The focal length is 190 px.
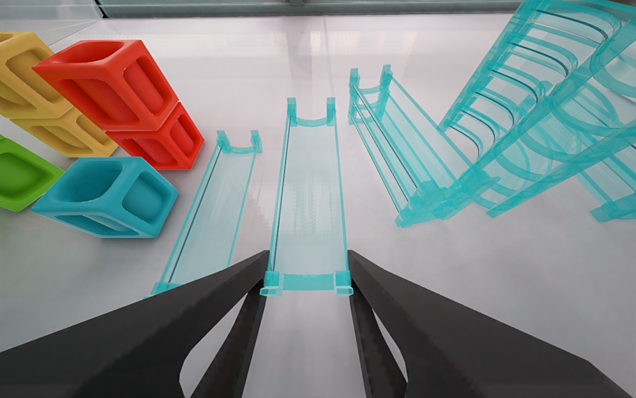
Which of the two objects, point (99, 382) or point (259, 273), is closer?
point (99, 382)

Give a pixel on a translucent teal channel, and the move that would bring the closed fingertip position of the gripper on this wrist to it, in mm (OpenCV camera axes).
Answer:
[434, 160], offset (89, -60, 37)

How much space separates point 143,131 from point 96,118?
1.08 inches

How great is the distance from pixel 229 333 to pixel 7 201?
23.6cm

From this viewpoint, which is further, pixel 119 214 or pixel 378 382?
pixel 119 214

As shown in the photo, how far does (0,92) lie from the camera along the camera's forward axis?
13.9 cm

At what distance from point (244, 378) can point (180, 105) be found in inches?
8.04

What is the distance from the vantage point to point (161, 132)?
5.82 inches

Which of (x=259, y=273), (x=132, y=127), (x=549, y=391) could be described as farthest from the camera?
(x=132, y=127)

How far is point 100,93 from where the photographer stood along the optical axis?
0.405 ft

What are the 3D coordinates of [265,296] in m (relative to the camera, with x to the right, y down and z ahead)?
(-0.025, 0.046, 0.088)

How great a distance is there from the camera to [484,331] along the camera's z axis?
31mm

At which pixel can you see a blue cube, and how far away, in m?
(141, 195), 0.134 m

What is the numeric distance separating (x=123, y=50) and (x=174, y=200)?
0.10 metres

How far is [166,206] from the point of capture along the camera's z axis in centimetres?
15.3

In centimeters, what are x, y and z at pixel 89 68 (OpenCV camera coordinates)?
(-13.3, -7.6, 10.9)

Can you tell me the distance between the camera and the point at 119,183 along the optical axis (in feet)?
0.39

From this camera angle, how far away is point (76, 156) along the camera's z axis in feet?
0.62

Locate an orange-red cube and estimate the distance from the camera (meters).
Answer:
(174,150), 0.162 meters

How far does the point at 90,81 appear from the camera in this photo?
4.61 inches
